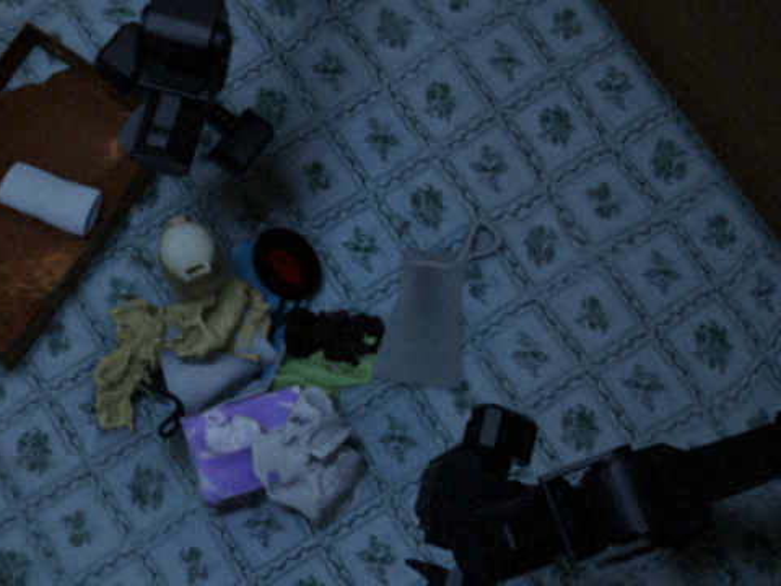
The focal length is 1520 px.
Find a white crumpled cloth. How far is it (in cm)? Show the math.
Position in the image: (331, 477)
Endpoints: (270, 499), (350, 426)
Apparent size = √((350 - 270)² + (499 - 426)²) = 108 px
Real size ≈ 11.5 cm
Distance from the camera = focal length × real size / apparent size = 1520 × 11.5 / 108 = 161.9 cm
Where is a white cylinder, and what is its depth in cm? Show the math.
Position in the image: (64, 212)
Endpoints: (1, 181), (97, 216)
Apparent size = √((97 - 1)² + (216 - 181)²) = 102 px
Real size ≈ 11.6 cm
Distance from the camera = focal length × real size / apparent size = 1520 × 11.6 / 102 = 172.9 cm
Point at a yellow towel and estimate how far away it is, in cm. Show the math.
Position in the image: (117, 373)
Endpoints: (96, 384), (261, 292)
Apparent size = √((261 - 96)² + (384 - 292)²) = 189 px
Real size ≈ 20.9 cm
Distance from the camera = focal length × real size / apparent size = 1520 × 20.9 / 189 = 168.1 cm
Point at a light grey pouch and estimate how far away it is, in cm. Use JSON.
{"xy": [420, 313], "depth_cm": 167.8}
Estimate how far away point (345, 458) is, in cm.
160.8
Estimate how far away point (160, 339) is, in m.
1.625
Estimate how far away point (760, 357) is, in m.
1.672
